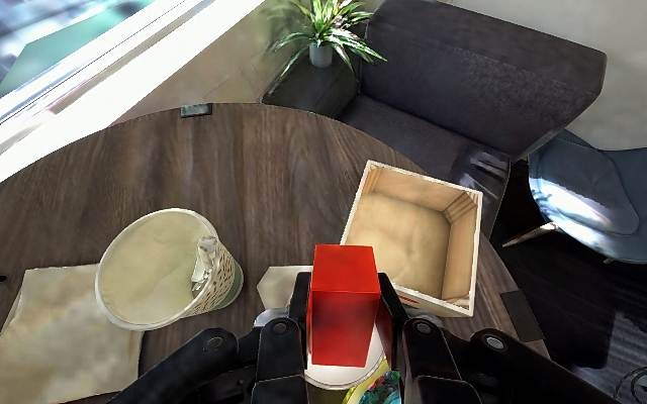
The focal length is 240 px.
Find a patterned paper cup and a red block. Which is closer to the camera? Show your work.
Patterned paper cup: at (147, 257), depth: about 21.6 cm
Red block: at (344, 329), depth: about 11.1 cm
Comparison: 11.1 < 21.6
Closer to the camera: red block
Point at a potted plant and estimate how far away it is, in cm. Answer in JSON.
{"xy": [325, 22], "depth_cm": 97.8}
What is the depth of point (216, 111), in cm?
39.9
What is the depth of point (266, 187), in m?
0.339
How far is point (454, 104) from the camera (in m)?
1.085
